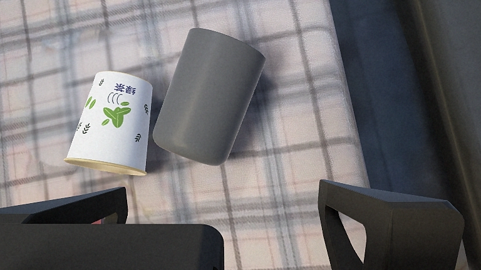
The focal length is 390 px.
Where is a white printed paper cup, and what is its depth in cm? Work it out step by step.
Pixel: (115, 109)
Edge pixels: (81, 116), (148, 127)
Size in the image = √((148 − 81)² + (127 − 116)²) = 68 px
Physical size ≈ 5.9 cm
Depth = focal length × physical size / size in the image = 390 × 5.9 / 68 = 33.8 cm
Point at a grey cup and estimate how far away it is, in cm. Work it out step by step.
Pixel: (230, 70)
Edge pixels: (185, 158), (231, 36)
Size in the image = √((231 − 185)² + (158 − 36)²) = 130 px
Physical size ≈ 10.3 cm
Depth = focal length × physical size / size in the image = 390 × 10.3 / 130 = 30.9 cm
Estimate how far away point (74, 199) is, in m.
0.137
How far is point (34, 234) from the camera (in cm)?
9.9
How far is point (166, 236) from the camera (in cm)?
9.8
